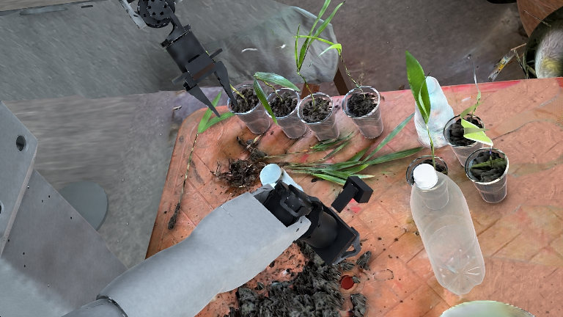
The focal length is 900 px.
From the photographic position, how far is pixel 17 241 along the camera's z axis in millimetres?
1487

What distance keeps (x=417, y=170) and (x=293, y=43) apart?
739 millimetres

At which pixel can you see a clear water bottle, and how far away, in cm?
[432,213], 129.0 cm

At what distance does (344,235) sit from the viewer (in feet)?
4.70

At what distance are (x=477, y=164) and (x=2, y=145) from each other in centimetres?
77.0

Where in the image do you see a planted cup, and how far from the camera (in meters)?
[488,179], 1.493 meters

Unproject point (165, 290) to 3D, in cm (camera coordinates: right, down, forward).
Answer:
(-15.3, 17.3, 117.8)

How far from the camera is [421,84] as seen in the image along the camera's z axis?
1.44 metres

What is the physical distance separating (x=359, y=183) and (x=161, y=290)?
1.355 feet

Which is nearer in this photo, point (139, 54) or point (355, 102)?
point (355, 102)

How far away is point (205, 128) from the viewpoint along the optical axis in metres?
1.88

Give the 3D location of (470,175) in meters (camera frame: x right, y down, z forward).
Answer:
(0.319, 0.028, 1.509)

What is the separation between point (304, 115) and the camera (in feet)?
5.58

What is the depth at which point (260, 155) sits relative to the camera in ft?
5.82

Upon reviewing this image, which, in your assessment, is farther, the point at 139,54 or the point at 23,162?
the point at 139,54

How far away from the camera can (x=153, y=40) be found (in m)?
2.01

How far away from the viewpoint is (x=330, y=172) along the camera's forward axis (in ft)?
5.57

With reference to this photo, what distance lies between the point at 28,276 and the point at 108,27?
2.286ft

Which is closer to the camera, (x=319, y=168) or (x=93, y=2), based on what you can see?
(x=319, y=168)
